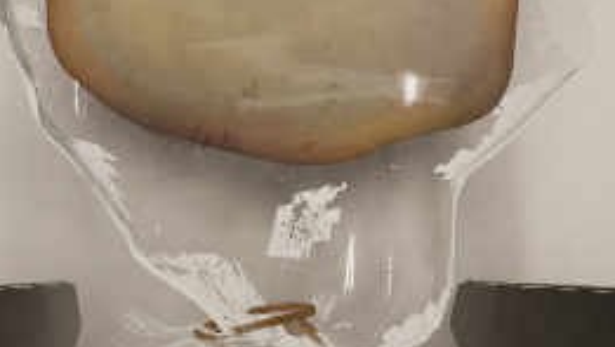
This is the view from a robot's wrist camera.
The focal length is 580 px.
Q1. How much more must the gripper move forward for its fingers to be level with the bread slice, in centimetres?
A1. 1.7 cm.

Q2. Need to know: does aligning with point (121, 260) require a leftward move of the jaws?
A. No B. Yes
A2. B

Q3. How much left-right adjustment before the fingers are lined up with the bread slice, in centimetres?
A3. Right: 0.4 cm.

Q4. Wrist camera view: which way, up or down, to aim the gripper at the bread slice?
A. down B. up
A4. B

